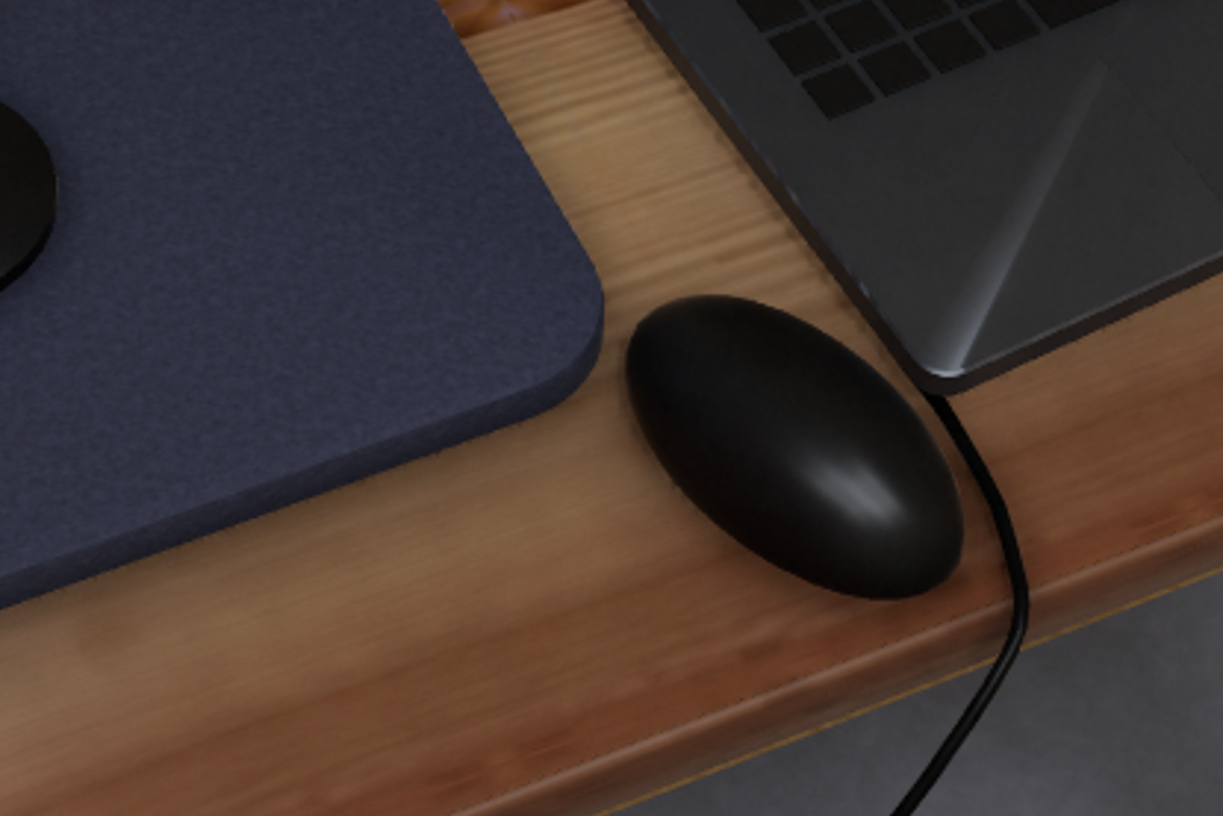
- I'm wondering whether the mouse is less wide than 10 cm. Answer yes or no.
- yes
- Estimate the actual length of the mouse.
- roughly 10.6 cm
